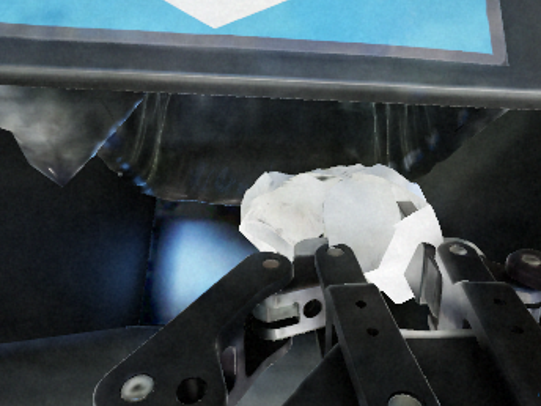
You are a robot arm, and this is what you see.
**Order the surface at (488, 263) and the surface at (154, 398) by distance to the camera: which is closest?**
The surface at (154, 398).

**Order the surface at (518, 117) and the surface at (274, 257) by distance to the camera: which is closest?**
The surface at (274, 257).

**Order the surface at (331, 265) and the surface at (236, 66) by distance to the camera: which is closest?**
The surface at (331, 265).

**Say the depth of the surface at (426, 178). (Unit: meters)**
Approximately 0.529 m.

